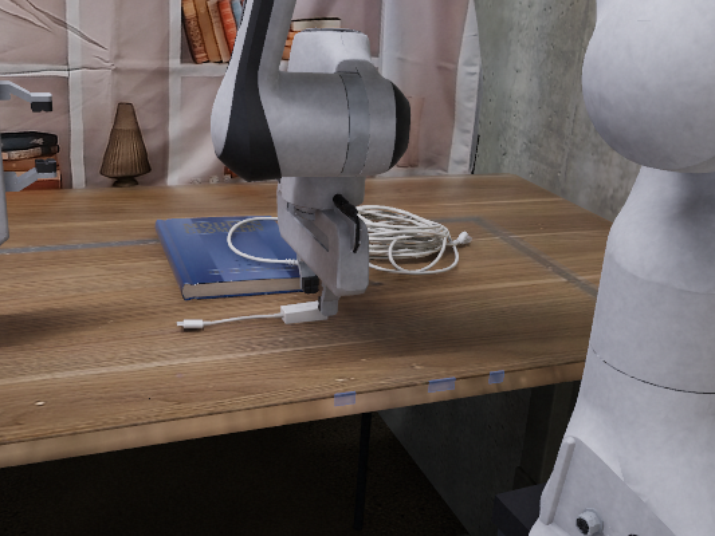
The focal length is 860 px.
**Question:** I need to know if pixel (672, 464) is closer than 0.23 m to the camera.
**Answer:** no

**Question:** Estimate the true distance between pixel (189, 115) and the white connector at (291, 311).
**Answer:** approximately 0.585 m

**Question:** Give the 3D distance separating pixel (590, 217) and pixel (23, 66).
**Answer:** approximately 0.913 m

